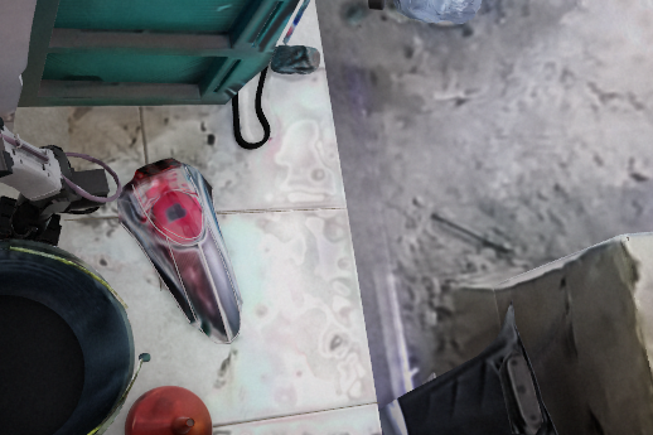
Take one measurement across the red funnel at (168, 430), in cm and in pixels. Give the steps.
True size ≈ 15.2 cm
Edge pixels: (124, 430), (212, 430)
Size in pixels = 212 - 124 = 88 px
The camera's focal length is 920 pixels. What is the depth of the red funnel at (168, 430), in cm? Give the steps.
Depth = focal length · true size / size in pixels = 920 · 15.2 / 88 = 158.9 cm
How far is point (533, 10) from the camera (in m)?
2.349
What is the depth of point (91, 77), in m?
1.687
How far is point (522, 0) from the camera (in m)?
2.344
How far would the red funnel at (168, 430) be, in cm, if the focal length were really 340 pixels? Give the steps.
Depth = focal length · true size / size in pixels = 340 · 15.2 / 88 = 58.7 cm
